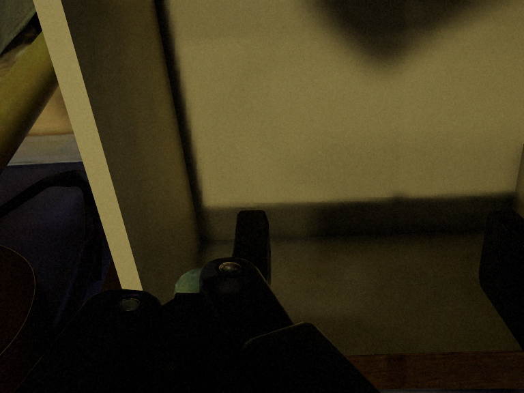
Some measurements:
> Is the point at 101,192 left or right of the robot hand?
Left.
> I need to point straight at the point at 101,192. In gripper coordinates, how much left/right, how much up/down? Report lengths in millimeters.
114 mm to the left; 49 mm down.
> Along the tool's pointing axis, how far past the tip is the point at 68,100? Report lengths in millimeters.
~148 mm.
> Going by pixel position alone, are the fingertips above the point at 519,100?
No.
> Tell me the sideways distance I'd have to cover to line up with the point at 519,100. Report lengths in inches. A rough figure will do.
7 in to the right.
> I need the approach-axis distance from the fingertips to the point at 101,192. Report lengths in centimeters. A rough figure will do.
~16 cm.
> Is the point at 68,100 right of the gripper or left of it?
Left.
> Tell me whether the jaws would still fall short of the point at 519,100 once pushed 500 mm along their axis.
No.
